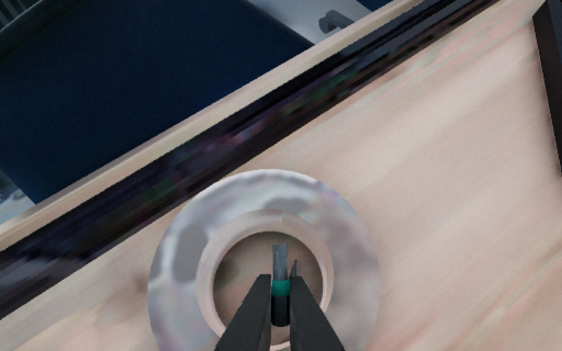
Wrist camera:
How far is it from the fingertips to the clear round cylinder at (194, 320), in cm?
4.0 centimeters
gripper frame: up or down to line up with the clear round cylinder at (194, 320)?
down
